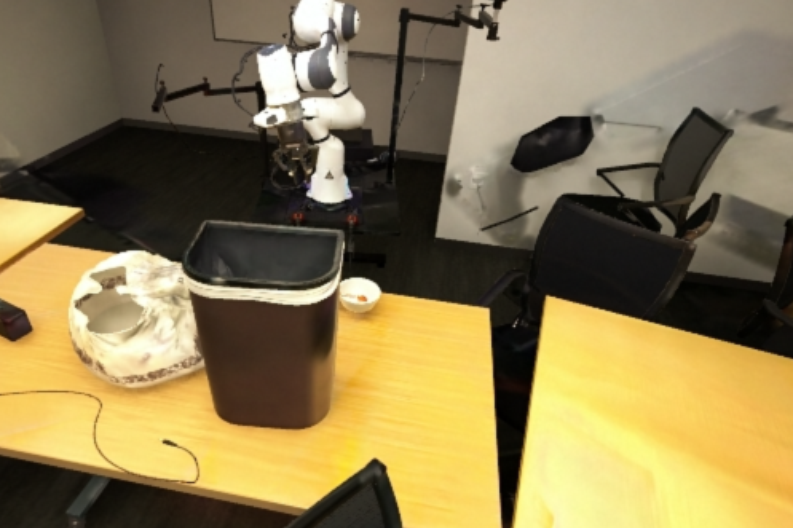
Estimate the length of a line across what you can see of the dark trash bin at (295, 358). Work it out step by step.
Physical size: about 27.7 cm
Edges: (204, 363), (336, 348)
Size in pixels = sqrt((336 - 204)^2 + (363 - 348)^2) = 133 px
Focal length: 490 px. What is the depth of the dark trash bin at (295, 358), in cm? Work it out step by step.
Depth = focal length * physical size / size in pixels = 490 * 27.7 / 133 = 102.1 cm
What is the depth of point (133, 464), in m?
1.017
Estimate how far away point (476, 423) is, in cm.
115.5
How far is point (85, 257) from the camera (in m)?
1.640
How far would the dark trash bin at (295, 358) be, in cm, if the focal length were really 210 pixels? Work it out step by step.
Depth = focal length * physical size / size in pixels = 210 * 27.7 / 133 = 43.7 cm
